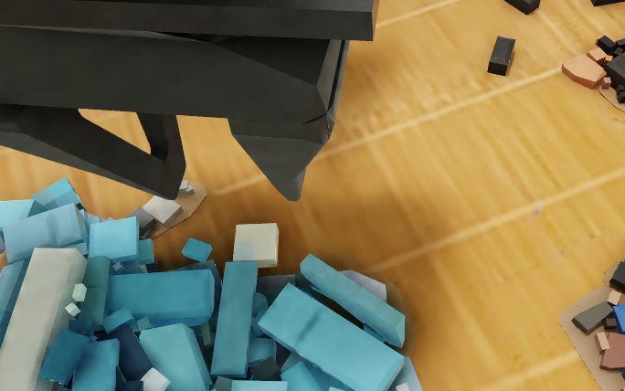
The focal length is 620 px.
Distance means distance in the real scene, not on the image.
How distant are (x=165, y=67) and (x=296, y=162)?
1.50 inches

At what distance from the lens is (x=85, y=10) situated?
103mm

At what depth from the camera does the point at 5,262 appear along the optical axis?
0.741ft

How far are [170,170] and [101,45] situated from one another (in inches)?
3.39

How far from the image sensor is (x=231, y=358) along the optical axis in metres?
0.20

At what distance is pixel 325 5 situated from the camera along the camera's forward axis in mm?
95

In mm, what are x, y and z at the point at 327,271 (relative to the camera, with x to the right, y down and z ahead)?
(5, 26, 212)

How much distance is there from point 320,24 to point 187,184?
15.9 centimetres

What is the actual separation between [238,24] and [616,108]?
20.3 centimetres

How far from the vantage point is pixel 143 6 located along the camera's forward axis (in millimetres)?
100

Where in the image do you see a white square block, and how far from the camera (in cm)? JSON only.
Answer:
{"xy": [252, 237], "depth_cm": 22.9}

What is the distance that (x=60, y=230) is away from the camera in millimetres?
227

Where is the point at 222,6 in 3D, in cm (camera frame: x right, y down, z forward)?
(-1.4, -2.9, 9.7)

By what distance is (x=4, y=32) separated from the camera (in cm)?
11.3

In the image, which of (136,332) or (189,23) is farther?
(136,332)

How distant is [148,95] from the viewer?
0.12 metres

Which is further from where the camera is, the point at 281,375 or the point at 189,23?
the point at 281,375

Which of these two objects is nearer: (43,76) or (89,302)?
(43,76)
